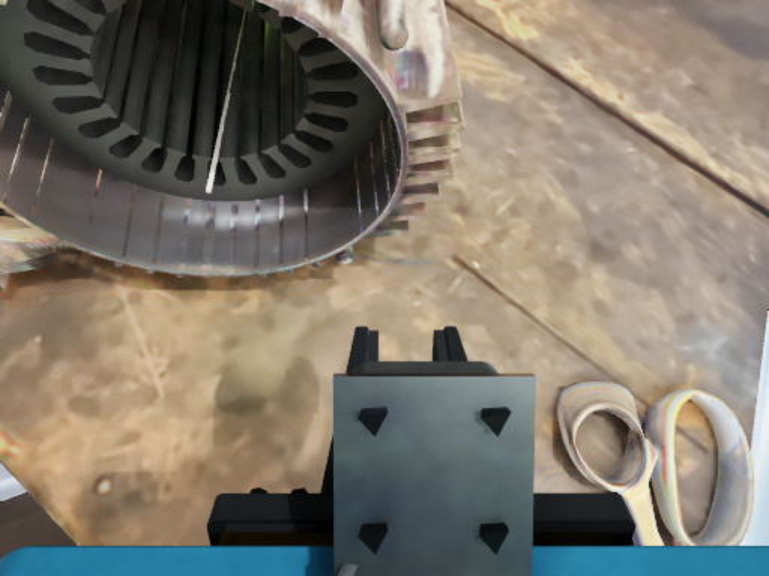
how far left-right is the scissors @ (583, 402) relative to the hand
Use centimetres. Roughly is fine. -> Right by 8 cm
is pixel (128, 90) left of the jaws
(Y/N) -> Y
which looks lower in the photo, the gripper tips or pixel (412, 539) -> Pixel (412, 539)
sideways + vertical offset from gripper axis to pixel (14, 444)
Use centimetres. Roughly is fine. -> Left by 16 cm / down by 6 cm
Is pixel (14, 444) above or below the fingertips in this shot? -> Below
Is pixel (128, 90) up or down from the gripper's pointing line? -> Up
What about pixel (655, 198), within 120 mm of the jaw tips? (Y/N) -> N
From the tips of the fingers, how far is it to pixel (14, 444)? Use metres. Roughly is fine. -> About 0.18 m
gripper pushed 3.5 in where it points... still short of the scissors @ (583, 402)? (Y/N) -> N
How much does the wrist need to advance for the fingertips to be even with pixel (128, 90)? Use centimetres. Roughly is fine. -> About 8 cm
